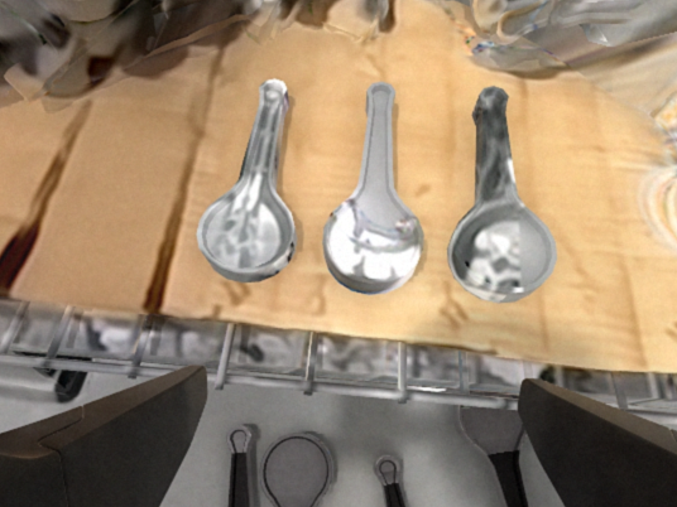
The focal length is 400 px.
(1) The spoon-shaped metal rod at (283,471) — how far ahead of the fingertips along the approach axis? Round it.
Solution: 16 centimeters
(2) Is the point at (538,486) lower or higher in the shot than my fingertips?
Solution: lower
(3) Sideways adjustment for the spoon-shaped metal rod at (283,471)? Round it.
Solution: left 5 centimeters
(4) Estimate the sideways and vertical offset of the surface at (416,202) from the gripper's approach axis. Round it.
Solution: right 4 centimeters, up 5 centimeters
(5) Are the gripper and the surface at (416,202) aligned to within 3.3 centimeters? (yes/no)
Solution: no
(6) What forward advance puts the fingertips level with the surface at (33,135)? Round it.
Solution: 18 centimeters
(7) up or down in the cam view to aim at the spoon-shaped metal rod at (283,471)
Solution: down
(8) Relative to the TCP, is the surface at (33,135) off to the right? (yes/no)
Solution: no
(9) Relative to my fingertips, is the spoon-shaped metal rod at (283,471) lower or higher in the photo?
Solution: lower
